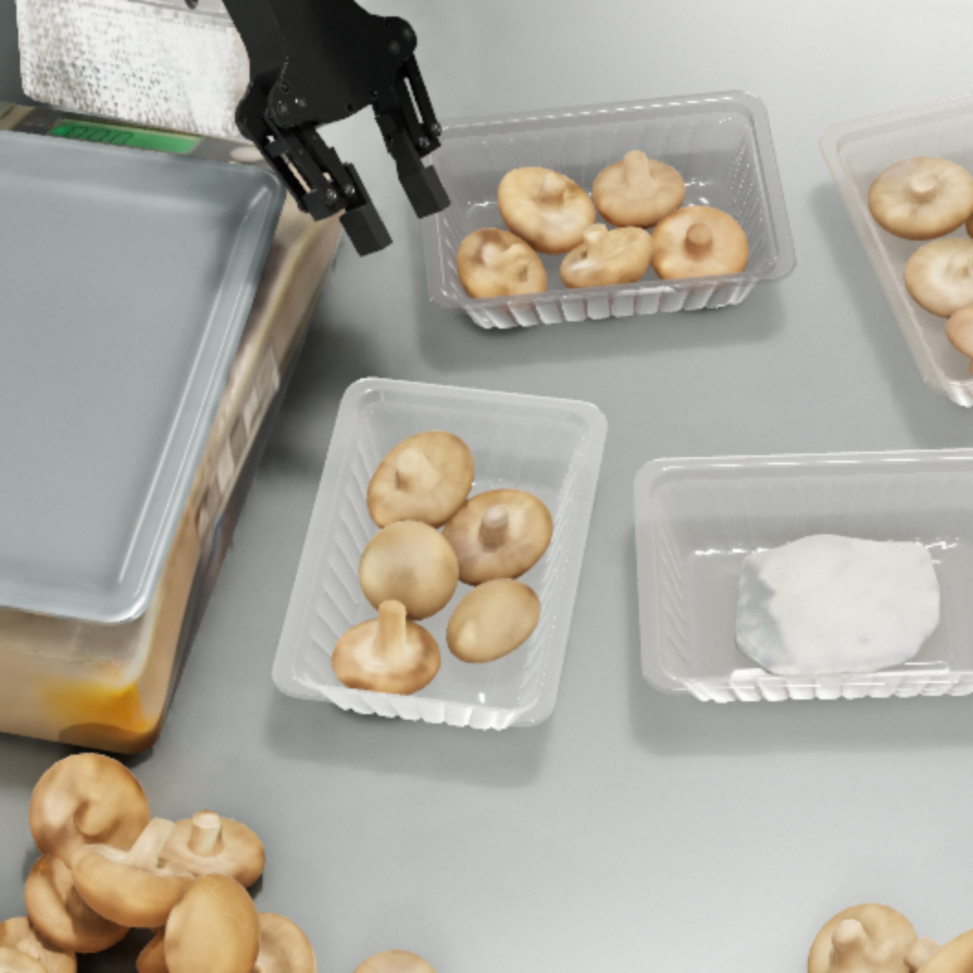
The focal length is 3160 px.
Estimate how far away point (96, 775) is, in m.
1.278
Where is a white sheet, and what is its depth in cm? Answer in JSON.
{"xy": [883, 588], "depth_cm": 135.2}
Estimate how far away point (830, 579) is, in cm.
135.8
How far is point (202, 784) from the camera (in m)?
1.326
